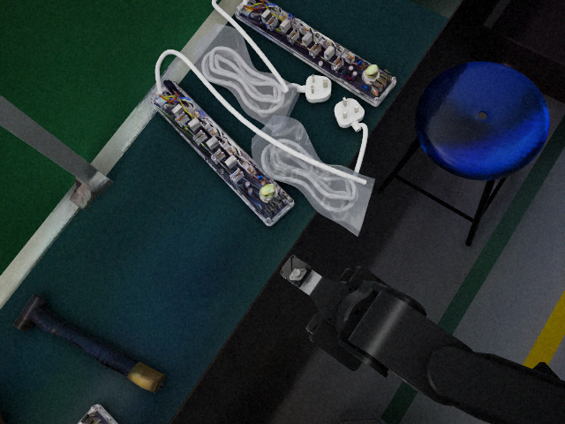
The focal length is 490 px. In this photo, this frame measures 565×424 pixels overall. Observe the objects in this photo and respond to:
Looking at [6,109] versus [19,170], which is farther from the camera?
[19,170]

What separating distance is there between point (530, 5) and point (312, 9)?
1160 mm

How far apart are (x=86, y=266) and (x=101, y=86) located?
0.36 meters

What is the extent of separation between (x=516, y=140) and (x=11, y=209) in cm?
108.5

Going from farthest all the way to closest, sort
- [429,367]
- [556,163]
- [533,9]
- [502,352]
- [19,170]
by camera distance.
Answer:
[533,9] → [556,163] → [502,352] → [19,170] → [429,367]

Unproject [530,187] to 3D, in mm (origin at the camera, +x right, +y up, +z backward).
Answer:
(774, 76, -1516)

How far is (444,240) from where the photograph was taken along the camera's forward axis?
1.50 metres

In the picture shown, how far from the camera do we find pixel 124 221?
854 mm

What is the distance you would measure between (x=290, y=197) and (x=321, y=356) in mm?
788

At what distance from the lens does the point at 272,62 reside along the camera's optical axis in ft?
2.99

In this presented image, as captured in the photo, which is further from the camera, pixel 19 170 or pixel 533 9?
pixel 533 9

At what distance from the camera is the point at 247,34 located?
93.7cm

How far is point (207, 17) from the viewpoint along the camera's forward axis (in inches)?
38.00

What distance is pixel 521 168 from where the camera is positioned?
112.6 centimetres

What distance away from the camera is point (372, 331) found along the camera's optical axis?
44.6 cm

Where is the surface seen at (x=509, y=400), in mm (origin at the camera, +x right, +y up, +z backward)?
(192, -160, -411)

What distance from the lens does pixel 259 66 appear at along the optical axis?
2.991 ft
